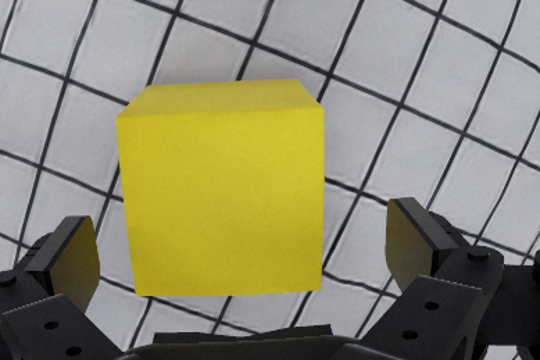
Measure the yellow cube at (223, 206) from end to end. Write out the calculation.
Actual span ≈ 8.8 cm
Edges: (218, 82), (227, 295)
Span in pixels = √((227 − 218)² + (295 − 82)²) = 213 px
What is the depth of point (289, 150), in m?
0.174
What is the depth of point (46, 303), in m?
0.083
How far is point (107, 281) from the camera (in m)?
0.262
